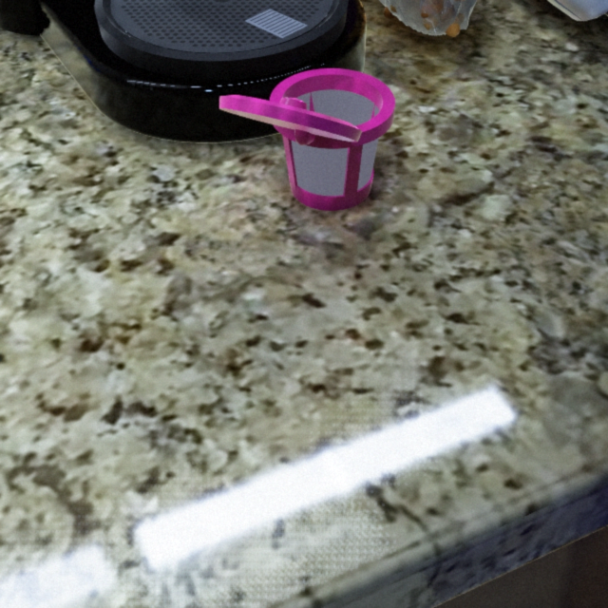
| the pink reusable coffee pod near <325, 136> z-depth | 0.354 metres. |
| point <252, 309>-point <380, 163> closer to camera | Point <252, 309>. |
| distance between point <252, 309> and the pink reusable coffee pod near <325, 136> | 0.071 metres. |
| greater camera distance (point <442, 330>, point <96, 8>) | Point <96, 8>. |
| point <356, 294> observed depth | 0.359 metres. |
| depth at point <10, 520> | 0.287 metres. |
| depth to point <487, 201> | 0.400 metres. |
